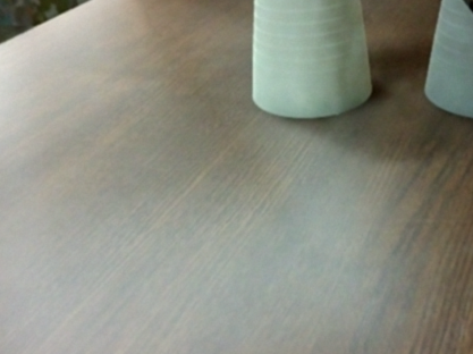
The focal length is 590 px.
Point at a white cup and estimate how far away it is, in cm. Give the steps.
Position in the image: (296, 51)
Edges: (254, 31), (364, 31)
Span in pixels = 364 - 254 = 110 px
Real span: about 6.5 cm
Distance from the camera = focal length * real span / span in pixels = 590 * 6.5 / 110 = 34.9 cm
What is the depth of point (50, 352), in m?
0.214
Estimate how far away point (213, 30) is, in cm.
50.1
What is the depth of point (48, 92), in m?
0.420
